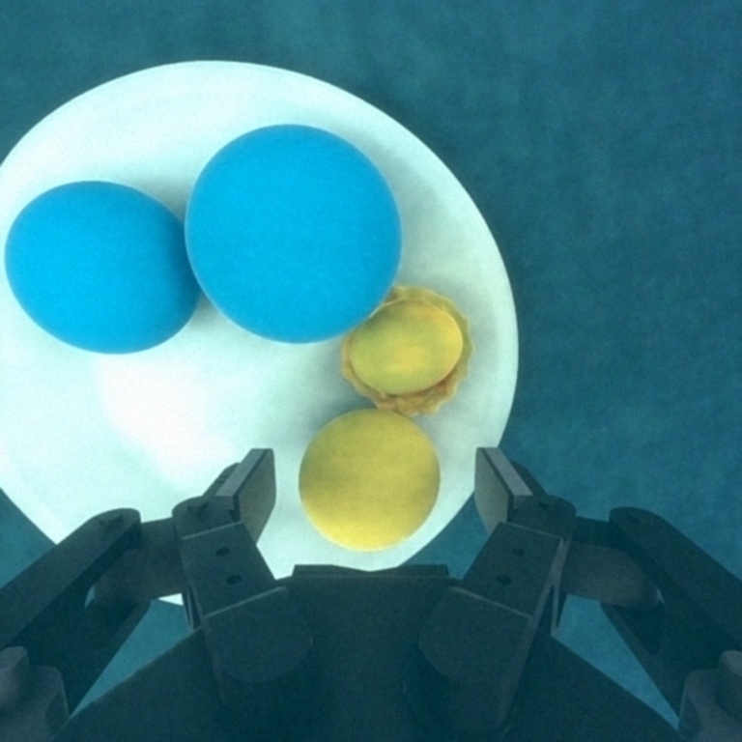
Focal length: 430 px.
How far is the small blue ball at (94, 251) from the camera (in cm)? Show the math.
True size ≈ 4.7 cm
Edges: (75, 181), (123, 354)
Size in the image = √((123 - 75)² + (354 - 181)²) = 180 px
Distance = focal length · true size / size in the image = 430 · 4.7 / 180 = 11.2 cm
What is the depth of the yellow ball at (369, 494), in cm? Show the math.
True size ≈ 4.6 cm
Edges: (369, 408), (369, 550)
Size in the image = 550 - 408 = 142 px
Distance = focal length · true size / size in the image = 430 · 4.6 / 142 = 13.9 cm
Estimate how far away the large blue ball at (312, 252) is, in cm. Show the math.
True size ≈ 5.6 cm
Edges: (214, 155), (372, 312)
Size in the image = √((372 - 214)² + (312 - 155)²) = 223 px
Distance = focal length · true size / size in the image = 430 · 5.6 / 223 = 10.8 cm
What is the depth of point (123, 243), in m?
0.110
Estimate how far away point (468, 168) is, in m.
0.161
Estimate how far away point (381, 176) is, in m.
0.118
